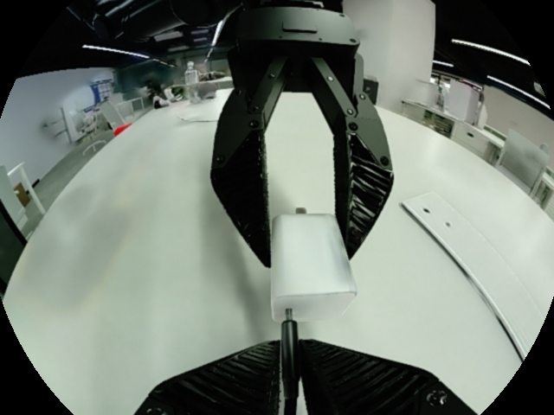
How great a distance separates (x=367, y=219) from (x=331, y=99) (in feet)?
0.234

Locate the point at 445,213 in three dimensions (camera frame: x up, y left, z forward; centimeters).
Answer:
(-0.8, -21.3, 19.1)

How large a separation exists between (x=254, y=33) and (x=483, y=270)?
0.938 ft

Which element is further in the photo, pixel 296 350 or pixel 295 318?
pixel 295 318

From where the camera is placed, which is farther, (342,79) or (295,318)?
(342,79)

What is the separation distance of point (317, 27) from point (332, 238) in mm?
129

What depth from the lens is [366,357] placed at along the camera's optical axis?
0.141ft

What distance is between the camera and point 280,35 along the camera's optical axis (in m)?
0.088

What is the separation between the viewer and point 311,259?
3.16 inches

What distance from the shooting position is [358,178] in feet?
0.303

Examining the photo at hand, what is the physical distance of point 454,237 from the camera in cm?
16.0

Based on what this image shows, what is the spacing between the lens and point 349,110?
0.096 metres

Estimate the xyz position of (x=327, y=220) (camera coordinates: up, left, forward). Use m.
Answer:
(-0.007, -0.025, 0.098)

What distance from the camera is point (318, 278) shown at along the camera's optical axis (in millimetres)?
73

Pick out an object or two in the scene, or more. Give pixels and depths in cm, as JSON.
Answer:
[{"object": "long white flat strip", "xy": [483, 277], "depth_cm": 11.4}, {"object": "white charger adapter", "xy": [307, 290], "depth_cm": 6.9}]

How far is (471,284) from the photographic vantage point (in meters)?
0.118

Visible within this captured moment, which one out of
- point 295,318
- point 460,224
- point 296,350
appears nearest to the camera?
point 296,350

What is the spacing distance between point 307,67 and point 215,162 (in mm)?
92
